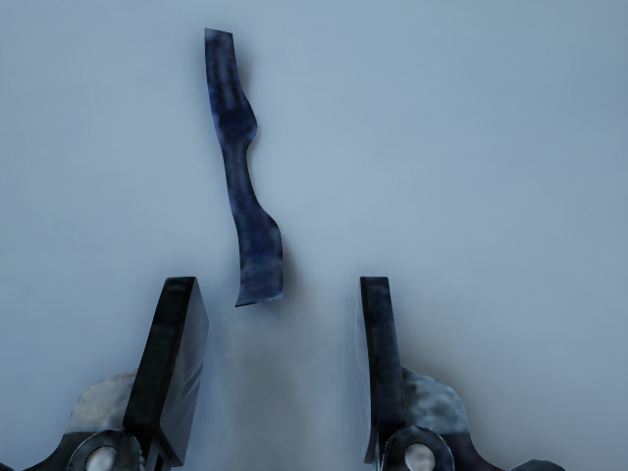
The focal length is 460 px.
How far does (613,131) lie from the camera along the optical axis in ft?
0.49

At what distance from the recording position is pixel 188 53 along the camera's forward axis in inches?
6.33

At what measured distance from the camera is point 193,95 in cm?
15.6

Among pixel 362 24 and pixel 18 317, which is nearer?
pixel 18 317

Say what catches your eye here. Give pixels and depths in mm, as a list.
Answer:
- dark wavy strip [258,276]: 129 mm

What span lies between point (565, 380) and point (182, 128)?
138mm

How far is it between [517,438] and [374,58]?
0.409ft

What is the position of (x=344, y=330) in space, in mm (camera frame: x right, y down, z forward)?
(9, 27, 133)

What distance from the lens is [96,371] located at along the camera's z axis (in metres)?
0.13

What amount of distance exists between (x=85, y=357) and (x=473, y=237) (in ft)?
0.39

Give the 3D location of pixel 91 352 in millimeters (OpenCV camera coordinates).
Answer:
(-64, 34, 133)

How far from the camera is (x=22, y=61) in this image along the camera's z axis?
0.16 m

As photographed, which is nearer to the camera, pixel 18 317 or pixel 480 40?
pixel 18 317

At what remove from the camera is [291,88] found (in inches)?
6.14

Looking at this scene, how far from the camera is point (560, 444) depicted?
0.405ft

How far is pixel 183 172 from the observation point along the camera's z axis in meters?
0.15

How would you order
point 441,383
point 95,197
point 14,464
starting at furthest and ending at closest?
point 95,197, point 14,464, point 441,383
